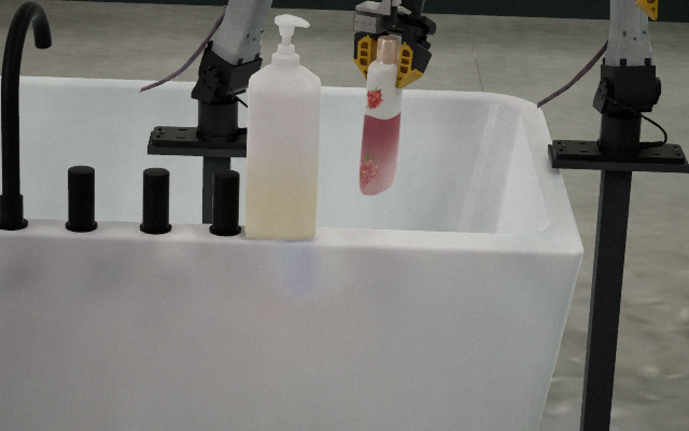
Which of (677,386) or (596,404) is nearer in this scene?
(596,404)

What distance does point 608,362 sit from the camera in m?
3.553

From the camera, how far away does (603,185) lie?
345.4 cm

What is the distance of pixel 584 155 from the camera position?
341.9 centimetres

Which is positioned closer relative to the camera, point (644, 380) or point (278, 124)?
point (278, 124)

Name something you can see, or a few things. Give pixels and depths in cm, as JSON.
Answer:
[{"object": "black gooseneck tub spout", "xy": [9, 113], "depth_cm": 304.7}, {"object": "white soap pump bottle", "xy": [285, 86], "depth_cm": 302.2}, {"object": "black tap knob", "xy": [159, 216], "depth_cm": 309.7}]

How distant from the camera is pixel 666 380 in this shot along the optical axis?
4.114 meters

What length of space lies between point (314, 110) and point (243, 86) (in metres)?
0.378

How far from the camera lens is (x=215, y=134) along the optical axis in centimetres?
340.8

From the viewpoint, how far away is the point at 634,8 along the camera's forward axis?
11.009 feet

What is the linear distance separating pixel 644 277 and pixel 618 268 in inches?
44.13

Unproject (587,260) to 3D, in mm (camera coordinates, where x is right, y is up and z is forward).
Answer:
(508, -94, 4683)

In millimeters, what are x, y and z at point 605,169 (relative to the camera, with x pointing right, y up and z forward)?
(399, 70, 3421)

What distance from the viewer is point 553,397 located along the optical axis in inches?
158.55

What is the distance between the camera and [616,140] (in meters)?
3.416

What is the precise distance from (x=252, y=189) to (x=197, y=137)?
0.378 metres

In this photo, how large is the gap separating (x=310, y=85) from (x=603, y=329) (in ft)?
2.520
